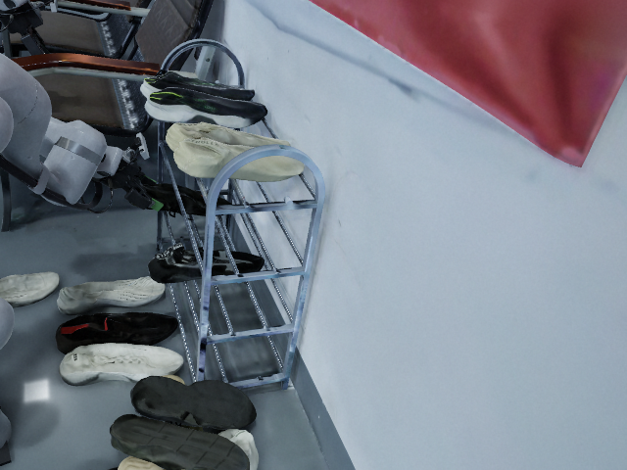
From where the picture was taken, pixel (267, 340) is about 1.42 m away.
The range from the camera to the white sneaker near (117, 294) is 1.40 m.
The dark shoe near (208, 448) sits 1.04 m from the camera.
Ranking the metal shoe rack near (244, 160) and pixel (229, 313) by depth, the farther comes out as pixel (229, 313).
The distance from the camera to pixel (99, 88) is 1.81 m.
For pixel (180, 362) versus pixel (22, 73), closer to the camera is pixel (22, 73).
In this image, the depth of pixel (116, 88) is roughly 1.90 m.
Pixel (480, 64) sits 0.62 m from the camera.
